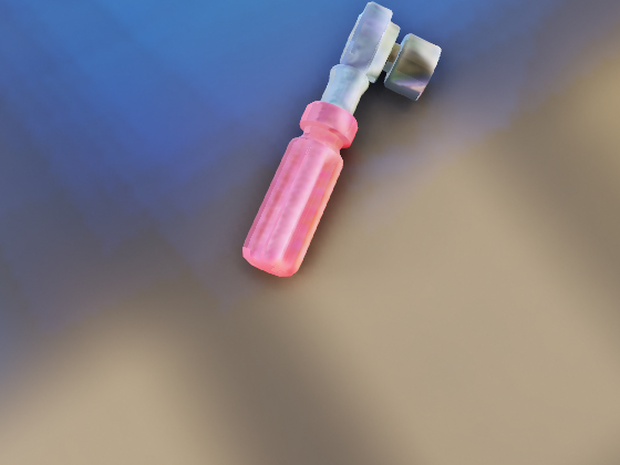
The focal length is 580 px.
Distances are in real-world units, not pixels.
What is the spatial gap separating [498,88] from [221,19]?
14.7cm

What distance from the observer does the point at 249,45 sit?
299 mm

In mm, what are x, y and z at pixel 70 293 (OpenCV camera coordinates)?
(-108, 28, 268)

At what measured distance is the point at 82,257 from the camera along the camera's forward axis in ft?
0.893

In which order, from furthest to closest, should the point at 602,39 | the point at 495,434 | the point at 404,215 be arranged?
the point at 602,39 → the point at 404,215 → the point at 495,434

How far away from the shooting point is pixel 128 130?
0.946 feet

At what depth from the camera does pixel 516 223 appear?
10.54 inches

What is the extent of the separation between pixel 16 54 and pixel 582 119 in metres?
0.288

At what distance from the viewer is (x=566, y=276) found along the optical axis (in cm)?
26.0

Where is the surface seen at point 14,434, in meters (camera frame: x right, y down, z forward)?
(-0.124, 0.085, 0.253)

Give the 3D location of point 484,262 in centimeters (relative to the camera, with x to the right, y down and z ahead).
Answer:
(8.0, 1.4, 26.3)

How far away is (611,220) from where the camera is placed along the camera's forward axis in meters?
0.266

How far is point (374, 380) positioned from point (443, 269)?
0.191 ft

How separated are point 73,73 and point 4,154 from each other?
5.2 cm

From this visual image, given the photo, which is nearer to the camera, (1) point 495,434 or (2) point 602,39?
(1) point 495,434

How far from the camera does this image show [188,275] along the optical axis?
0.268 metres

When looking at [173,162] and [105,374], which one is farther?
[173,162]

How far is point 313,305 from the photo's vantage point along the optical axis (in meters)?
0.262

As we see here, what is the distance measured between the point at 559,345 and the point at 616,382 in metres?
0.027

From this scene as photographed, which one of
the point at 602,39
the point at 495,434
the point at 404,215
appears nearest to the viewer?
the point at 495,434

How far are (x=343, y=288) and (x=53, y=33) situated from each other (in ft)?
0.658

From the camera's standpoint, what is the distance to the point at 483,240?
0.266 m

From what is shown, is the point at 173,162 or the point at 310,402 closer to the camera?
the point at 310,402
